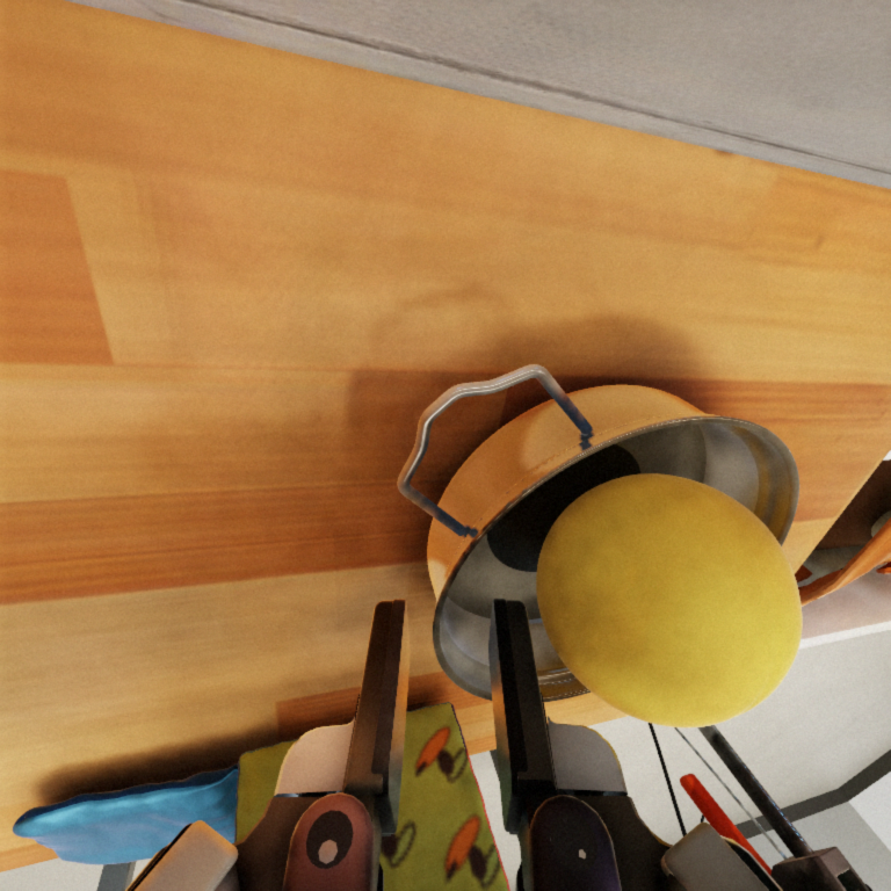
Quick one: lateral offset from the jaws to the orange cloth at (847, 574), in m? Count left as positive.

-0.221

From fingertips to the spot at (283, 45), what's the distance, in m?

0.114

How far left or right of the fingertips is the spot at (372, 478), in m? Positive means left.

0.019

Is the spot at (350, 104) within a radius of 0.05m around the gripper fingertips? (Y/N)

N

What forward distance along the gripper's axis separates the fingertips from the orange cloth at (847, 574), in m?

0.101

